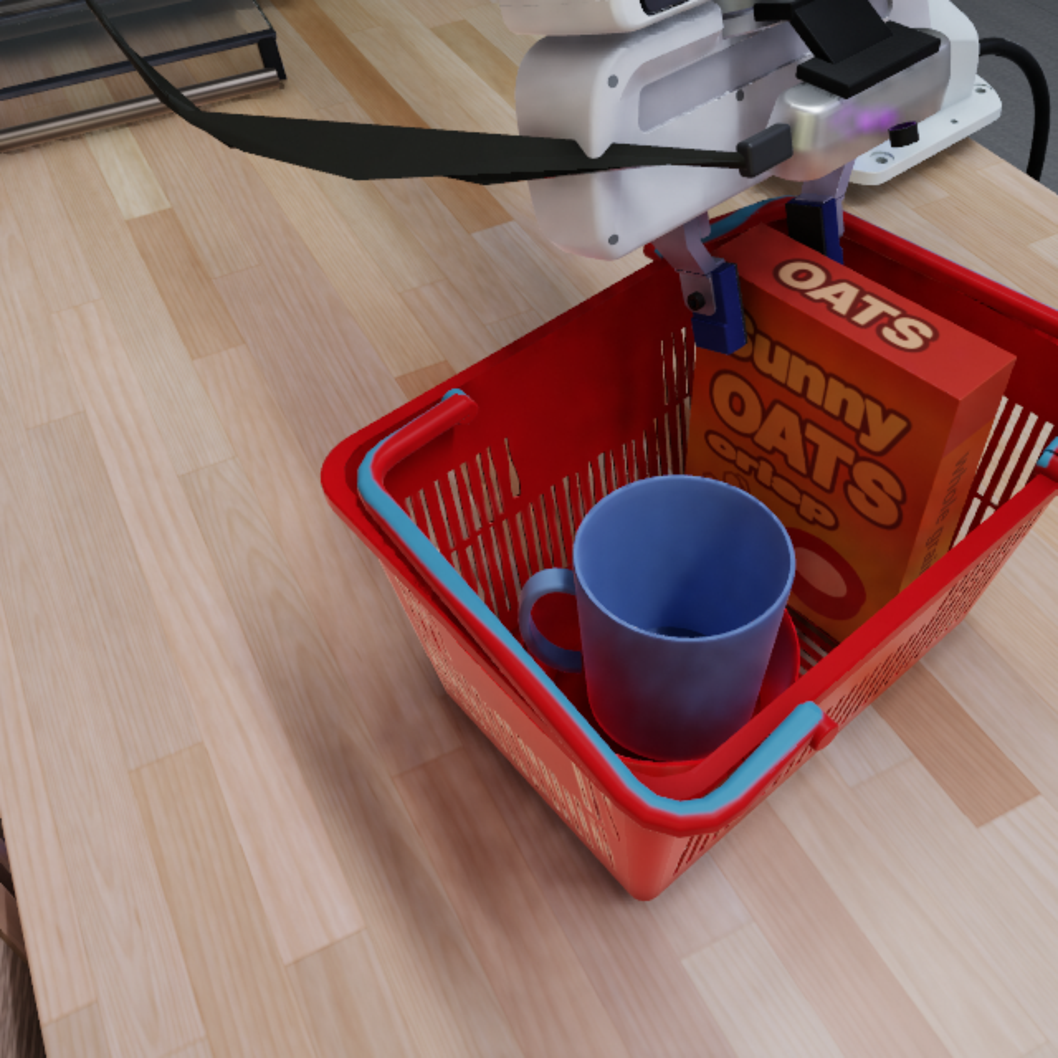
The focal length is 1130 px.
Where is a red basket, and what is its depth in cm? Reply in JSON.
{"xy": [574, 419], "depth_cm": 52.4}
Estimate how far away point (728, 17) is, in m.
0.405
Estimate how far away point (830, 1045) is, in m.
0.428
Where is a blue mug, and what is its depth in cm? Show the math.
Location: (678, 690)
Edge pixels: (588, 696), (772, 512)
Apparent span = √((772 − 588)² + (696 − 512)²) = 260 px
Physical span ≈ 11.4 cm
Depth = focal length × physical span / apparent span = 1130 × 11.4 / 260 = 49.5 cm
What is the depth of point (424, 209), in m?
0.828
